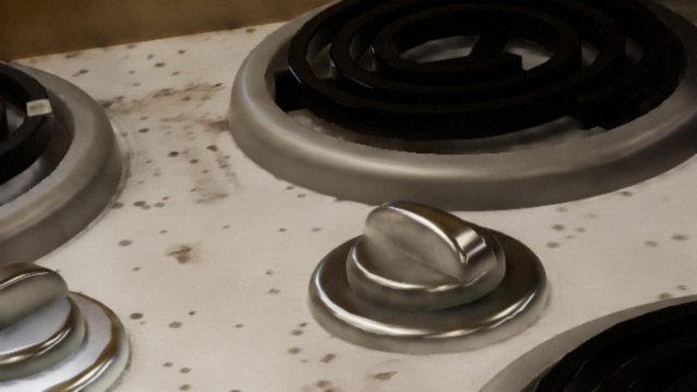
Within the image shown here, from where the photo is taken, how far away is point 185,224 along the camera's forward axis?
19.32 inches

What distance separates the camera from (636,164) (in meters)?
0.494

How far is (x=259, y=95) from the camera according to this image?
53.3 cm

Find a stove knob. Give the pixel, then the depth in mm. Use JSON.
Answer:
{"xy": [460, 269], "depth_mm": 433}

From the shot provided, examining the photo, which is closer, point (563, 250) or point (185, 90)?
point (563, 250)

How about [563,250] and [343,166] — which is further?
[343,166]

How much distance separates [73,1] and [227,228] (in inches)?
5.24

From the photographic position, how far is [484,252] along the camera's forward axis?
1.431 feet

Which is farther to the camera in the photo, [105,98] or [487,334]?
[105,98]

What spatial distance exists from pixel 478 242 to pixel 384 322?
2.7 cm

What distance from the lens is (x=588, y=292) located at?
0.448m

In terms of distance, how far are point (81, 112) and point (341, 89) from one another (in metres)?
0.069

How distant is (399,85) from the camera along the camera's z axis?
1.698 ft

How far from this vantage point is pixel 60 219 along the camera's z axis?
0.484 m

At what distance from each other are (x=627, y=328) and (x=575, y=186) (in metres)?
0.092

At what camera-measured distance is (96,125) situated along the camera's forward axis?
520 mm

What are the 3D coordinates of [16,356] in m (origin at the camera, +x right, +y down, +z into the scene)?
(-0.069, 0.034, 0.417)

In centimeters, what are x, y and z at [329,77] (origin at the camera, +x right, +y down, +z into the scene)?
(-0.5, -3.2, 53.8)
